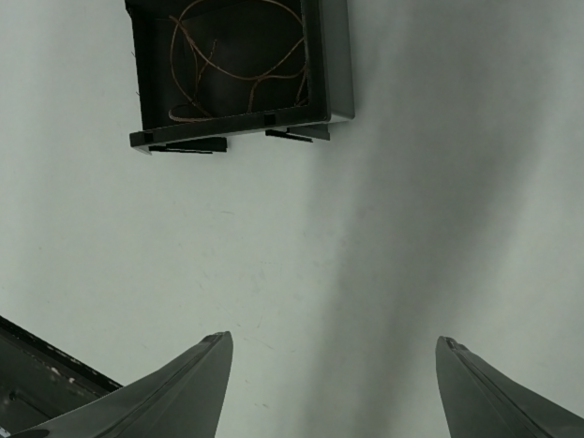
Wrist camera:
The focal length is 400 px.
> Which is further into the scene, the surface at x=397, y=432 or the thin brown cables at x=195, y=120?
surface at x=397, y=432
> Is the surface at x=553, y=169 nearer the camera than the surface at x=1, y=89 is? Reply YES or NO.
YES
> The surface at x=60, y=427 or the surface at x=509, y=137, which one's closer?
surface at x=60, y=427
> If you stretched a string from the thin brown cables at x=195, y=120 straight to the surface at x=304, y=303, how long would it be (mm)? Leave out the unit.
161
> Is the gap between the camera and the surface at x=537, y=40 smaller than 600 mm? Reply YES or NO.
YES
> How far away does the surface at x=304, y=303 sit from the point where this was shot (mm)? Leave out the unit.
323
